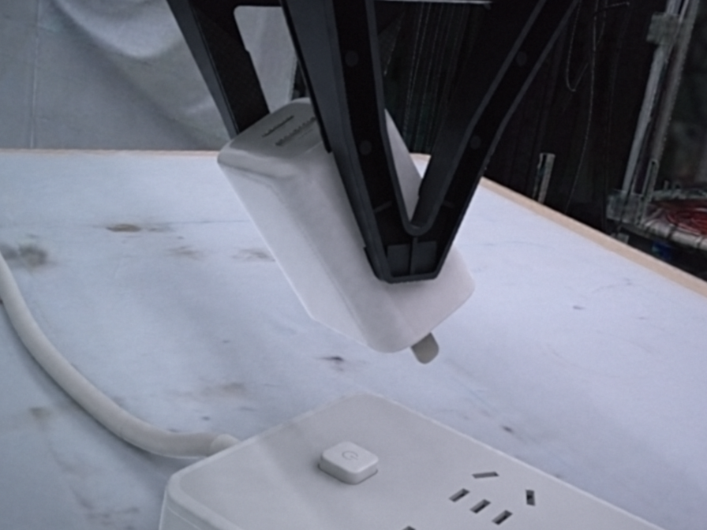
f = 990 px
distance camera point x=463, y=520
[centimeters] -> 24.2
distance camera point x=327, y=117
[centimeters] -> 18.8
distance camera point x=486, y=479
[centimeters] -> 26.2
